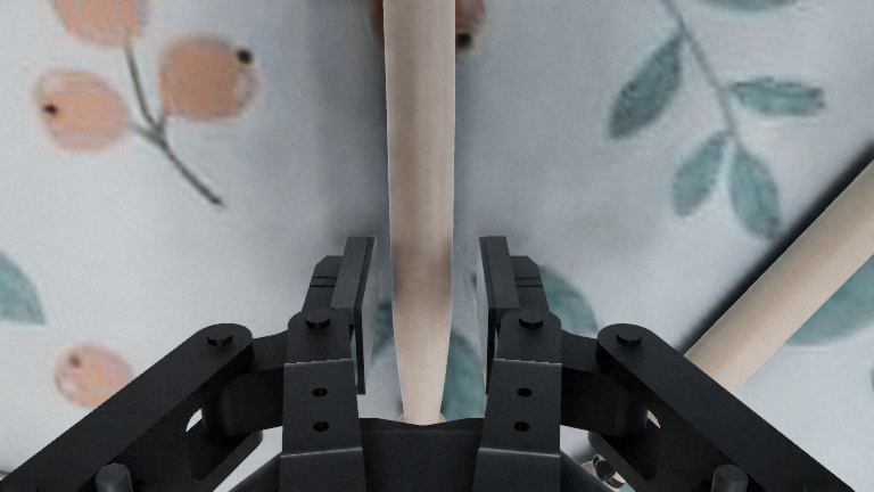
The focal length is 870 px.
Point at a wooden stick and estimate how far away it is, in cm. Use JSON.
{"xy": [825, 242], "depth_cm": 21.1}
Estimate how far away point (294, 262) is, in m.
0.227
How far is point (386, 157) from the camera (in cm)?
21.4
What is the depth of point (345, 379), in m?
0.147
